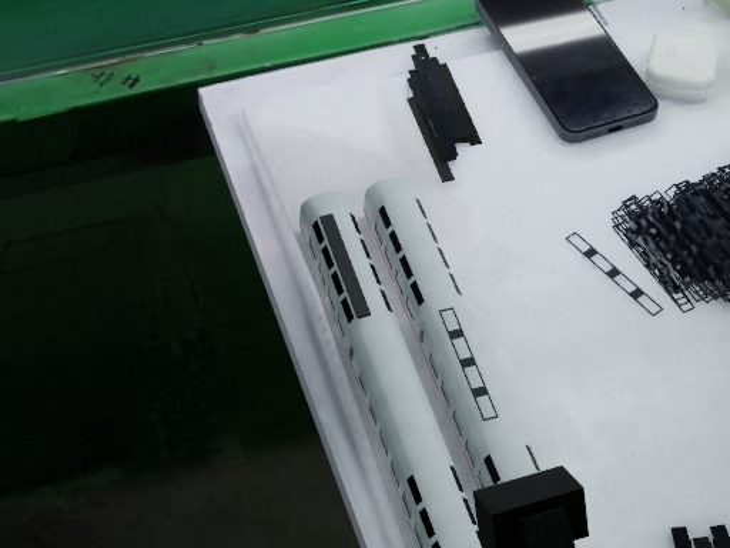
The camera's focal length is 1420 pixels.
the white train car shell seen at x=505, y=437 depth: 823 millimeters
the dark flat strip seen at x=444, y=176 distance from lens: 998 millimeters
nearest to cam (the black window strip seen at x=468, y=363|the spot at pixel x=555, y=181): the black window strip seen at x=468, y=363
